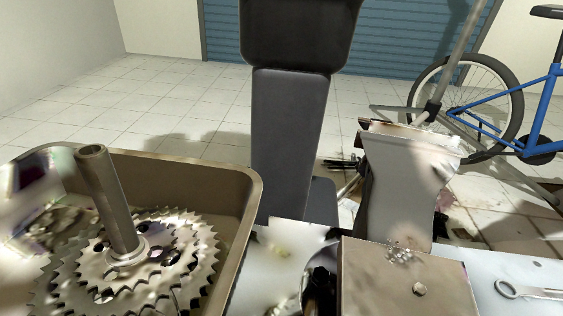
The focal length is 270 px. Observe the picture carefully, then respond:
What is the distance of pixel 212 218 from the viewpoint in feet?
1.126

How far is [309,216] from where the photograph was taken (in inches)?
40.16

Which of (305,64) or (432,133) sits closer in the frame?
(432,133)

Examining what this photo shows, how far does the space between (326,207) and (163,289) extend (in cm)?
88.1

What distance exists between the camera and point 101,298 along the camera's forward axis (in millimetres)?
236

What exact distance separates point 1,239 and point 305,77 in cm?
54.4

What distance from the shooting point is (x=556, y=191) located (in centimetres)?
159.9

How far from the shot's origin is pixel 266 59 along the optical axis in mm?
573

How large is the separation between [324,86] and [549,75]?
4.364 ft

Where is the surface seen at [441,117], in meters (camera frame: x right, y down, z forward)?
(0.907, -0.228, 1.614)

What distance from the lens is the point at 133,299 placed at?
0.226m

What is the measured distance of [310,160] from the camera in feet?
2.362

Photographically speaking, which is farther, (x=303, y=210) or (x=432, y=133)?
(x=303, y=210)

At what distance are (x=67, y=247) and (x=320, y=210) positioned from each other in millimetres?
867

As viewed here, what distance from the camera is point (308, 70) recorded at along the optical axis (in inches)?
23.16

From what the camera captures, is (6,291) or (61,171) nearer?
(6,291)

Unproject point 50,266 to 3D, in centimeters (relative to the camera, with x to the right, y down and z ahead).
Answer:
(-22.9, 10.8, 25.6)
